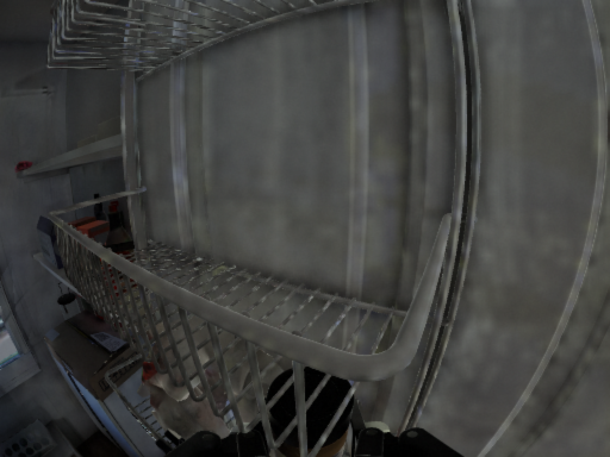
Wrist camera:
Tell me the distance between the camera and the door located at [352, 208].
1. 57.8cm
2. 38.4cm
3. 16.9cm
4. 25.5cm
3. 16.9cm
how far away is the door located at [352, 208] from the surface at [89, 451]
1. 204.0cm
2. 139.6cm
1. 204.0cm
Camera distance of the surface at [89, 451]?
1. 51.5cm
2. 92.9cm
2. 92.9cm
The surface at [517, 183] and the surface at [185, 155]: which is further from the camera?
1. the surface at [517, 183]
2. the surface at [185, 155]
2. the surface at [185, 155]
